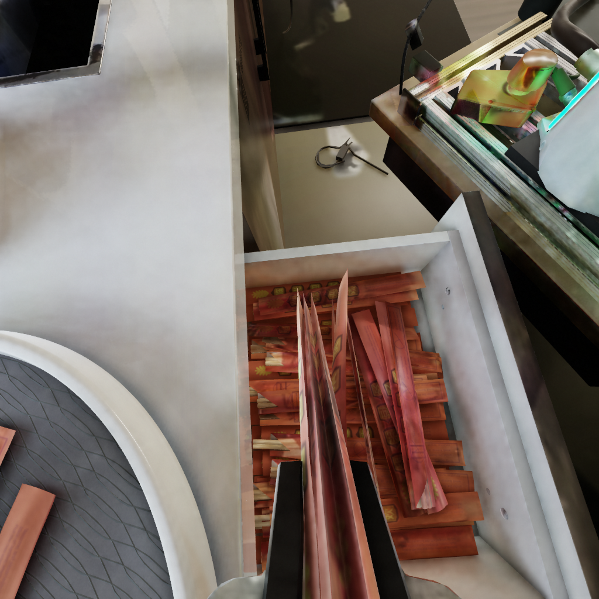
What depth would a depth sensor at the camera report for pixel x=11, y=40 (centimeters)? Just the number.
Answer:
39.1
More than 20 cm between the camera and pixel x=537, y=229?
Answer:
Yep
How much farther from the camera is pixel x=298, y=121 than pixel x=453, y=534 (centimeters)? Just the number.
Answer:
110.7
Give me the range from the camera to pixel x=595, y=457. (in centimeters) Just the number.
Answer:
90.4
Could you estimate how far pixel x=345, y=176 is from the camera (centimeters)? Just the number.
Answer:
128.7
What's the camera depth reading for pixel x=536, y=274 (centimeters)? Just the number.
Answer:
36.6
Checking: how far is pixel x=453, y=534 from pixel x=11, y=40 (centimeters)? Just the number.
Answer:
84.9
